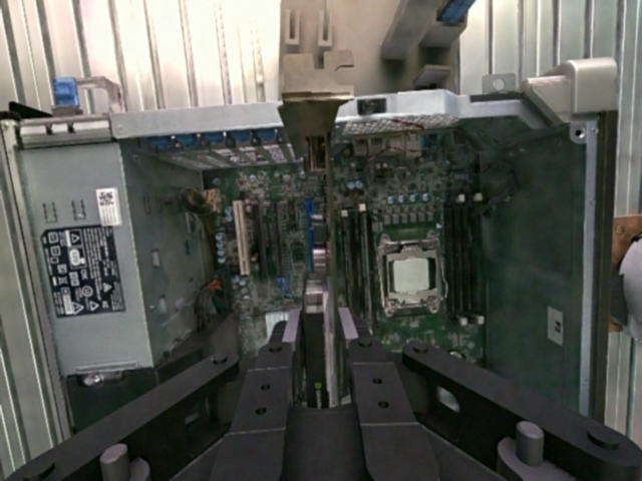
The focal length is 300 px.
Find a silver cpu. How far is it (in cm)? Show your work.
Location: (407, 274)
Edge pixels: (409, 256), (411, 294)
Span in the image = √((411 − 409)² + (294 − 256)²) = 38 px
Physical span ≈ 4.7 cm
Depth = focal length × physical span / span in the image = 300 × 4.7 / 38 = 37.1 cm
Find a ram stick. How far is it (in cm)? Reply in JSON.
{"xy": [350, 286], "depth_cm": 33.8}
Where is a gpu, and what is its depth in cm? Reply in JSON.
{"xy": [313, 116], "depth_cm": 9.8}
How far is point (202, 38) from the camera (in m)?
0.35
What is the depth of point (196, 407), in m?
0.25
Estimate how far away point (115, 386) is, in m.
0.23
